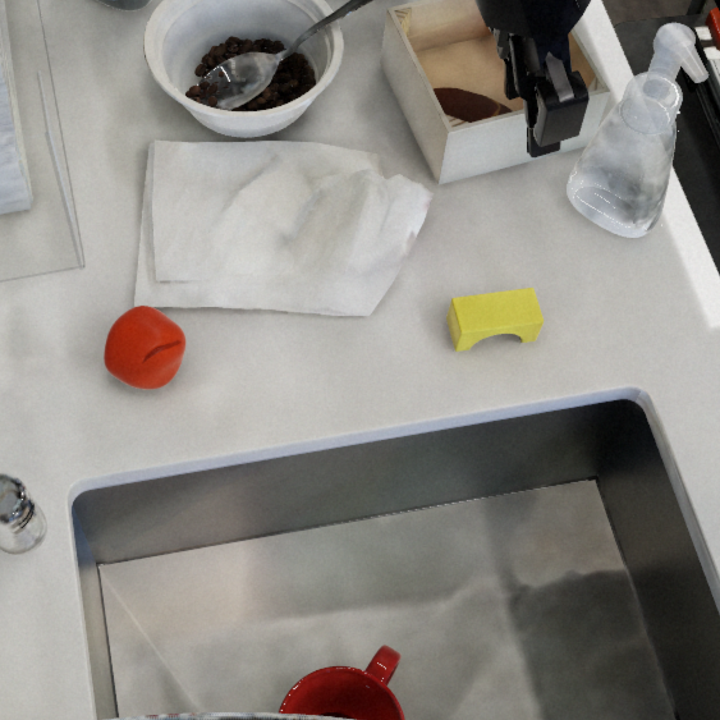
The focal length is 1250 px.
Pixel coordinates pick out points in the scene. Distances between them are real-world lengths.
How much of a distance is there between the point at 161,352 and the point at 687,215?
0.425m

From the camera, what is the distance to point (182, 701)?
3.095ft

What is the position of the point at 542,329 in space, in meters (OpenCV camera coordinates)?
(0.133, -0.022, 0.929)

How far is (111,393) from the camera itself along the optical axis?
2.888 feet

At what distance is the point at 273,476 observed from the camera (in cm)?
91.4

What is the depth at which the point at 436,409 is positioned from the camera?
89.0 centimetres

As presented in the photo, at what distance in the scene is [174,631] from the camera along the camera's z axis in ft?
3.176

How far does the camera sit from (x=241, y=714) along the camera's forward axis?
1.303 ft

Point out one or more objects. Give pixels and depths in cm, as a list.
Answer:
- white bowl (191, 28): 102.6 cm
- crumpled white paper towel (209, 207): 95.5 cm
- red rounded toy (147, 362): 84.7 cm

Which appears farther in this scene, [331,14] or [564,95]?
[331,14]

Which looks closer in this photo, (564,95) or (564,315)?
(564,95)

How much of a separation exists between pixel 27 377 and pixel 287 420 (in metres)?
0.188

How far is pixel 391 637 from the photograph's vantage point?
0.981 metres

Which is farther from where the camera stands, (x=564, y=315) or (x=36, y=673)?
(x=564, y=315)

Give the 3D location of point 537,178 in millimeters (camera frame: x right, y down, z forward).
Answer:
(139, -142, 999)

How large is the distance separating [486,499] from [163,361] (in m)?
0.324

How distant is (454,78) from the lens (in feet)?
3.413

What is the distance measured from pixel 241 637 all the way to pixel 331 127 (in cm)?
41.2
